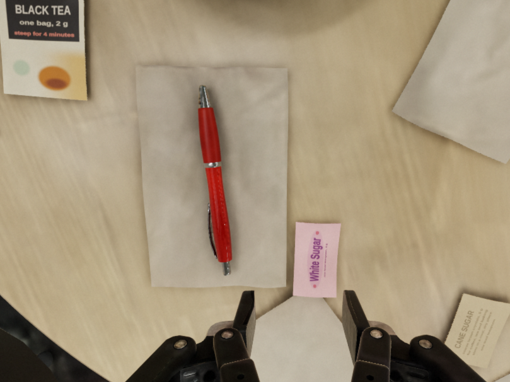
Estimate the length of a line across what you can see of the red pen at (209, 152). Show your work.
True span ~ 13.7 cm
Endpoints: (201, 85), (224, 275)
Span in the image = sqrt((224 - 201)**2 + (275 - 85)**2) = 191 px
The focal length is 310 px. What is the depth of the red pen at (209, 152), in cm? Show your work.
Depth = focal length * true span / span in the image = 310 * 13.7 / 191 = 22.2 cm
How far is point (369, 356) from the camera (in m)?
0.118
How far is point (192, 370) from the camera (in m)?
0.124
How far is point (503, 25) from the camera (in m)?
0.209
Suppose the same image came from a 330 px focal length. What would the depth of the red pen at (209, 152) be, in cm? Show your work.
Depth = focal length * true span / span in the image = 330 * 13.7 / 191 = 23.7 cm
